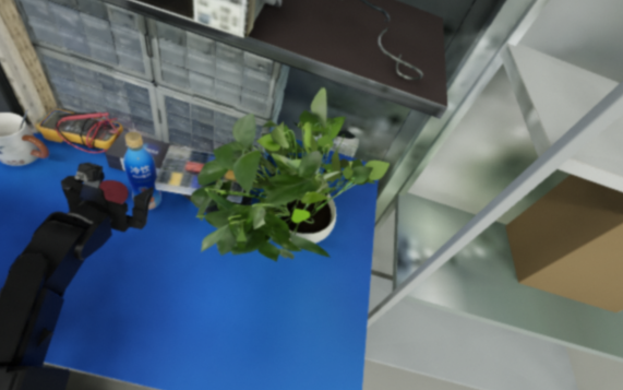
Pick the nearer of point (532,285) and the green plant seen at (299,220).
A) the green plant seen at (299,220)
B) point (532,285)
A
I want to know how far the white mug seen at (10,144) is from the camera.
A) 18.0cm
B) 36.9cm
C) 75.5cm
C
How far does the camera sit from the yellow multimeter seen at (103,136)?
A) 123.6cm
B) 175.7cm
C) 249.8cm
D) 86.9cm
D
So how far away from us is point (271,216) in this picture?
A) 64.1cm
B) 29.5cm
A
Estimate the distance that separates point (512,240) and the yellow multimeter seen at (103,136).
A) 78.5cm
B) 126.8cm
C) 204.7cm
B
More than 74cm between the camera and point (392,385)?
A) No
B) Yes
B
